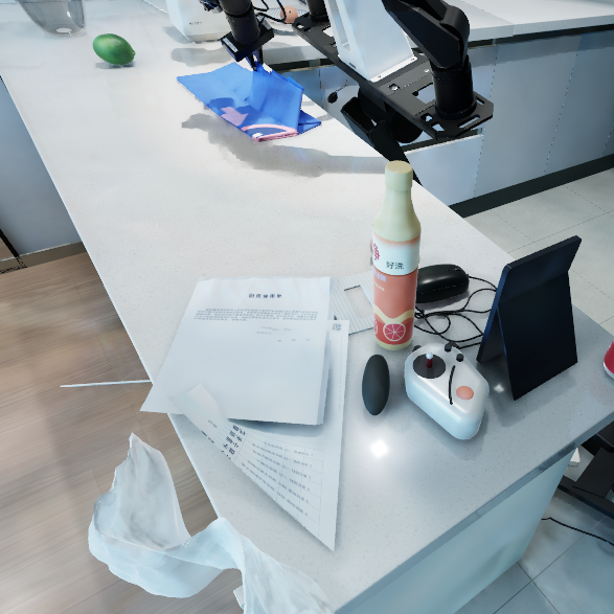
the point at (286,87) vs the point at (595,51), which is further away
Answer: the point at (595,51)
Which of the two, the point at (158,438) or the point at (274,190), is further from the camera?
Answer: the point at (158,438)
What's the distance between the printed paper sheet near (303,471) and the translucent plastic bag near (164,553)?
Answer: about 16.4cm
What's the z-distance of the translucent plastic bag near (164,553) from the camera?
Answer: about 39.4cm
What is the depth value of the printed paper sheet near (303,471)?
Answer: about 51.4cm
